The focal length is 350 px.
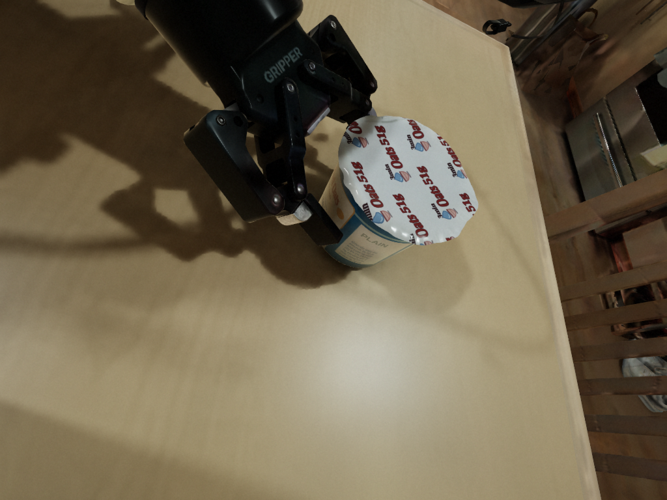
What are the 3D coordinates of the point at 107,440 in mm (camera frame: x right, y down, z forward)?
(-117, 99, 179)

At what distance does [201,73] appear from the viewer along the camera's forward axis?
0.18m

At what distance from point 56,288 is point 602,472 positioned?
67.69 inches

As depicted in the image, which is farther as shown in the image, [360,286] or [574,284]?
[574,284]

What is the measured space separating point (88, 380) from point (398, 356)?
19.5 cm

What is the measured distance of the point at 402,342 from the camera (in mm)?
266

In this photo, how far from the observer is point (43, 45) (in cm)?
25.0

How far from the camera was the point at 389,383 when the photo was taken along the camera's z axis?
0.25m

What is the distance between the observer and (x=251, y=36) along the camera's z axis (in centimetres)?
16.9

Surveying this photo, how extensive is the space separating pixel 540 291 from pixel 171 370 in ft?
1.10

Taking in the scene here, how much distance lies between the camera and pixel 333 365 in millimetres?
239

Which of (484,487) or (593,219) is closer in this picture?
(484,487)

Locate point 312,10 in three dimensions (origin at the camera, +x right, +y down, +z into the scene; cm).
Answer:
(-2.4, -26.7, 38.4)

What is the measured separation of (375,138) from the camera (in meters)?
0.22

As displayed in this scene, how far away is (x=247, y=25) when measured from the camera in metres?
0.17

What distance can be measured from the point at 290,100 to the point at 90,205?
144 millimetres

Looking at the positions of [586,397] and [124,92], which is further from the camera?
[586,397]
